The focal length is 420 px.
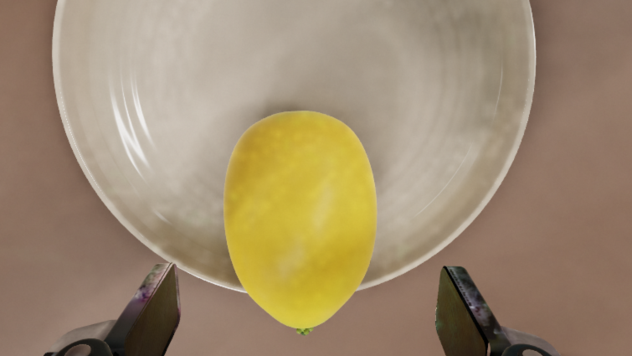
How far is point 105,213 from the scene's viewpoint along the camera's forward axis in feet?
0.73

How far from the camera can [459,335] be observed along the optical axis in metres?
0.12

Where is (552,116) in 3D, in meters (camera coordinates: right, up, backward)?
(0.116, 0.031, -0.206)

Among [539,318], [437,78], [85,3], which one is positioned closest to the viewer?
[85,3]

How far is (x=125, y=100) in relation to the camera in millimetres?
193

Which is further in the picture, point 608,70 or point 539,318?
point 539,318

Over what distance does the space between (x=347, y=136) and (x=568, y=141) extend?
0.408 feet

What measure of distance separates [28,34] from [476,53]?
8.15 inches

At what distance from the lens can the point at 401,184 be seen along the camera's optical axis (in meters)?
0.21

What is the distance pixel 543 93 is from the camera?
202mm

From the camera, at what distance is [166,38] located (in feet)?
0.61

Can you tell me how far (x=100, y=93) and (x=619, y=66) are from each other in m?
0.24

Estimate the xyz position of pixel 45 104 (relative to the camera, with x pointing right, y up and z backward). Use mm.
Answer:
(-132, 37, -203)

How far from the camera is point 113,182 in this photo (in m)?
0.19

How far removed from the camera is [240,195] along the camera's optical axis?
156 mm

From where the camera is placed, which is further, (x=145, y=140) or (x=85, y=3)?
(x=145, y=140)

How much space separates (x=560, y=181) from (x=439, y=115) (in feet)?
0.25
